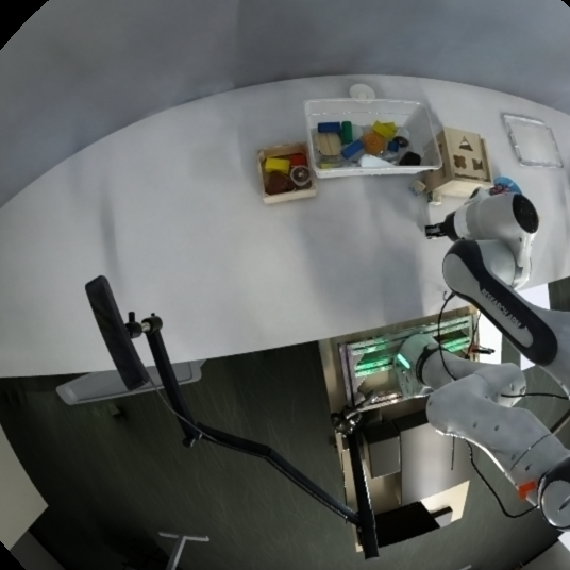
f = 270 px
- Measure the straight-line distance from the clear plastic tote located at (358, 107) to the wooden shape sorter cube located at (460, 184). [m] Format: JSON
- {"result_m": 0.324}
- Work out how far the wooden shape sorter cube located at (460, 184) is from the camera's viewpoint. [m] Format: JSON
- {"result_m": 0.540}
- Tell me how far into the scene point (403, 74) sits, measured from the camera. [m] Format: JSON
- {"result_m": 0.624}
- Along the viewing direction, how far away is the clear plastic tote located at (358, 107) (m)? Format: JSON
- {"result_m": 0.571}
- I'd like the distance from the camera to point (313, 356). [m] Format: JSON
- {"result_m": 1.780}
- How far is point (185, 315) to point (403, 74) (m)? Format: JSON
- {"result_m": 0.999}
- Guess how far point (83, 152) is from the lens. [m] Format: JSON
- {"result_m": 0.685}
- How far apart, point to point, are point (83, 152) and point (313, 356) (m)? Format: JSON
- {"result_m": 1.709}
